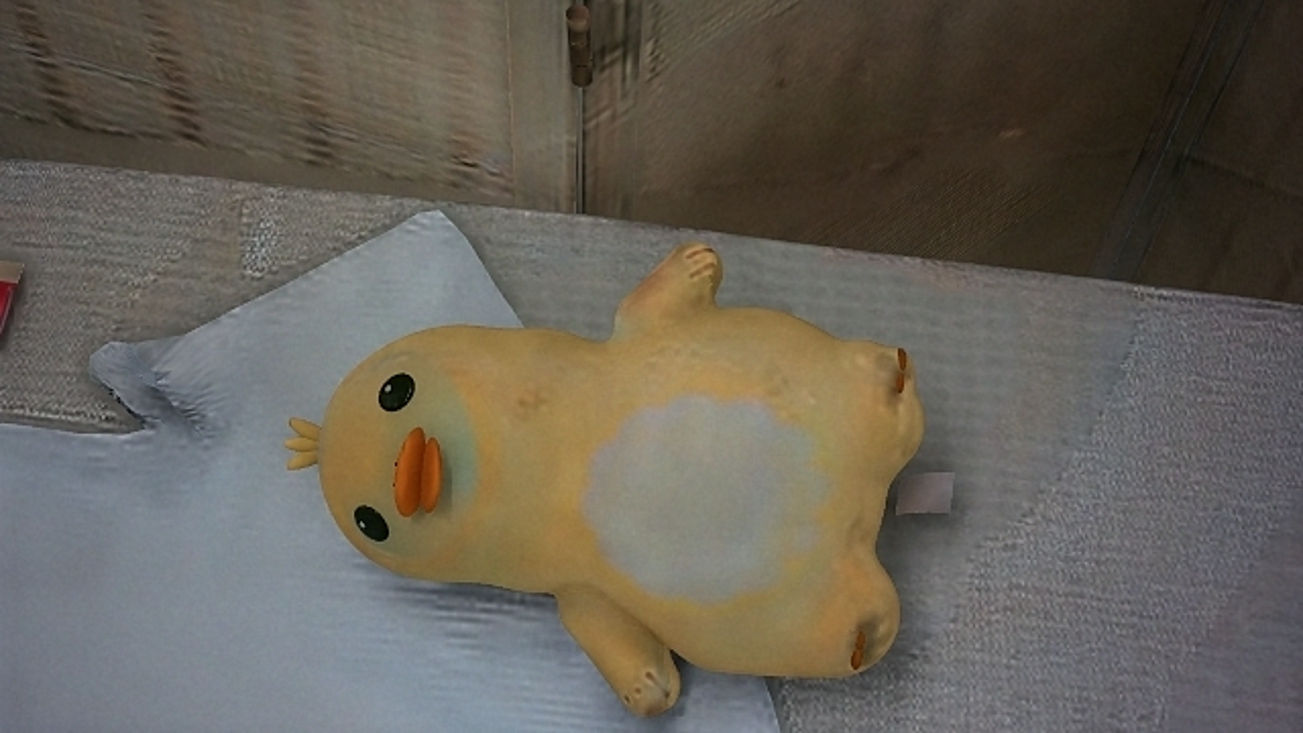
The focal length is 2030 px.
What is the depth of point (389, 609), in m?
0.735
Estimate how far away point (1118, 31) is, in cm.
114.4
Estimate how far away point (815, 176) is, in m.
0.995
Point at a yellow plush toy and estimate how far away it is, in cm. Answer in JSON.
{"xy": [691, 530], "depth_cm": 65.9}
